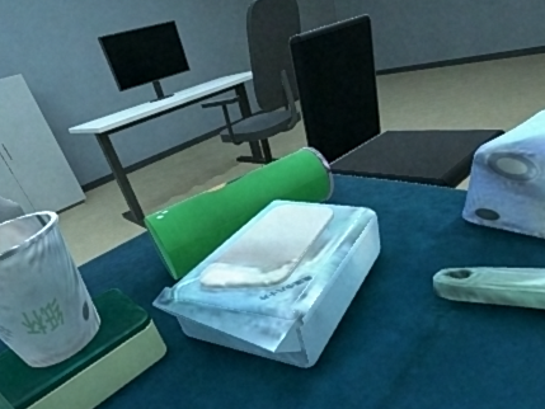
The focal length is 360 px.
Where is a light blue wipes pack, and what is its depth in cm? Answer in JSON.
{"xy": [305, 271], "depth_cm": 23.9}
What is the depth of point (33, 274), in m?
0.210
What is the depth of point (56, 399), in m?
0.230
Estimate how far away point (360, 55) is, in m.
1.269
